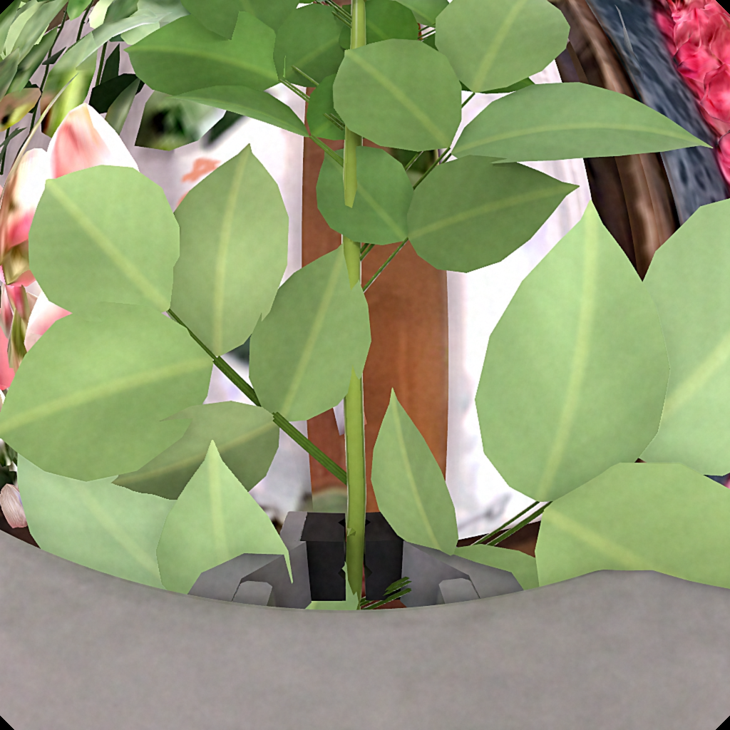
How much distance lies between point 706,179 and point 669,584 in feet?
0.689

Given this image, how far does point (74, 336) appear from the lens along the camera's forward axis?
49mm

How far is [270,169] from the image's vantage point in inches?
6.98

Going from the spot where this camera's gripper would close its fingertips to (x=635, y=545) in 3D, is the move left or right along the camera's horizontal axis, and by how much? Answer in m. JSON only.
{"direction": "right", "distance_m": 0.042}

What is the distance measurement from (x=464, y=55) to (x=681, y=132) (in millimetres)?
47

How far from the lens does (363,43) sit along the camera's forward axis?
0.067m

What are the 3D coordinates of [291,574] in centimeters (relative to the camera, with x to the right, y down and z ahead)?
(-1.5, 4.3, 6.1)

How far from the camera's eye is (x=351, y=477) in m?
0.070

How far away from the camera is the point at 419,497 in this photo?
0.063m

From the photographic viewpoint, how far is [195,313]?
0.061 m

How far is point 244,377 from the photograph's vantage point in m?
0.186

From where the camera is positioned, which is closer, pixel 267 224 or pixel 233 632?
pixel 233 632

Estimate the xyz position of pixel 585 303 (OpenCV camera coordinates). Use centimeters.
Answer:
(3.2, -0.9, 4.3)

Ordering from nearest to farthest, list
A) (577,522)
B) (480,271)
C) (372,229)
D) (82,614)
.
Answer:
(82,614) → (577,522) → (372,229) → (480,271)

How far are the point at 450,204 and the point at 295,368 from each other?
0.042m

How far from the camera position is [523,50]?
0.047 m

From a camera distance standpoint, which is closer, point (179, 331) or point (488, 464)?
point (179, 331)

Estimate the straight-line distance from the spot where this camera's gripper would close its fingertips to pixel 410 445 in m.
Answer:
0.040

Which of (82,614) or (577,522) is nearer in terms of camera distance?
(82,614)

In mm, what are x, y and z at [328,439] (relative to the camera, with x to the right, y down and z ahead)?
(-19, 39, 180)

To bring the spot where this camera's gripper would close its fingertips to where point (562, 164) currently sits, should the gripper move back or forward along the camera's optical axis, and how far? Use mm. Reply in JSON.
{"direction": "forward", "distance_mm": 91}

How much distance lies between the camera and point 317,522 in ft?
0.250

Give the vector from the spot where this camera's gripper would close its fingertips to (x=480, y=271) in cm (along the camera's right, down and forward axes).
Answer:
(6.8, -9.8, 9.8)

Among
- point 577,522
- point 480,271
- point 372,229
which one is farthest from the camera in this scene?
point 480,271

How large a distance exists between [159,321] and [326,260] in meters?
0.034

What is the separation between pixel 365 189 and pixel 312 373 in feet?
0.131

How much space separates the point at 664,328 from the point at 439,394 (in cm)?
14.3
